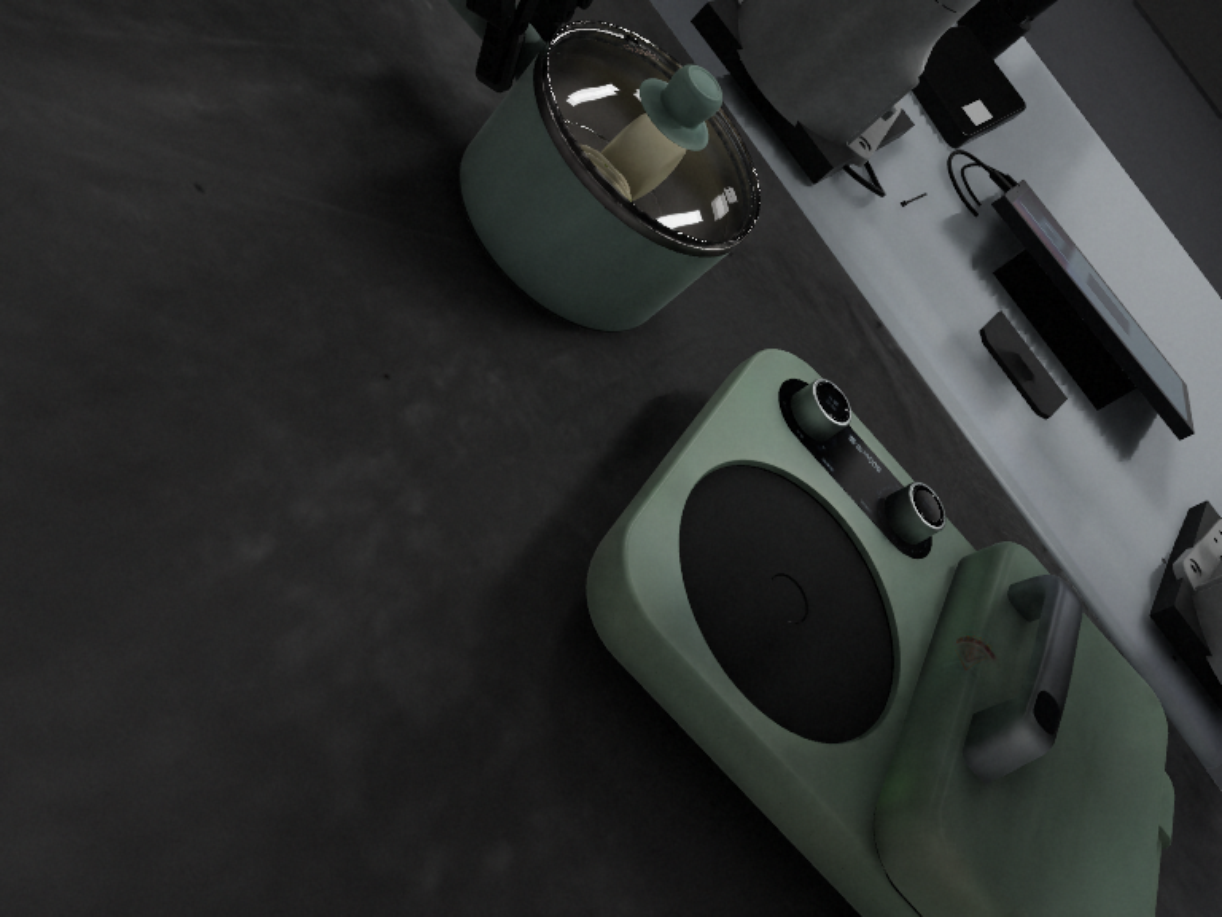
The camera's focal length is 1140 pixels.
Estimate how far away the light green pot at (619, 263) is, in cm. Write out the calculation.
Actual size ≈ 14.7 cm
Edge pixels: (487, 120), (671, 300)
Apparent size = √((671 − 487)² + (300 − 120)²) = 257 px
Depth = focal length × actual size ÷ apparent size = 1140 × 14.7 ÷ 257 = 65.2 cm
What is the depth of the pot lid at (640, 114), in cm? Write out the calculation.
Actual size ≈ 15.5 cm
Edge pixels: (557, 31), (753, 227)
Apparent size = √((753 − 557)² + (227 − 31)²) = 277 px
Depth = focal length × actual size ÷ apparent size = 1140 × 15.5 ÷ 277 = 63.8 cm
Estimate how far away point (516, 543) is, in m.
0.569
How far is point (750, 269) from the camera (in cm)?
82.9
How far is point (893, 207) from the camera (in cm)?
101.8
